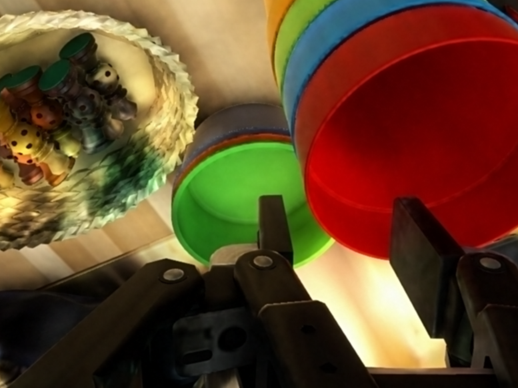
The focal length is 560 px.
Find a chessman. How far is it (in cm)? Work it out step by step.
Position in the image: (115, 96)
Edges: (70, 40), (137, 107)
Size in the image = sqrt((137 - 70)^2 + (107 - 40)^2) = 95 px
Actual size: about 6.7 cm
Distance from the camera = focal length * actual size / size in the image = 560 * 6.7 / 95 = 39.5 cm
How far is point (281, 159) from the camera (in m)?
0.440
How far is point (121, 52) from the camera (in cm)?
39.8
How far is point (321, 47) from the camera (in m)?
0.185
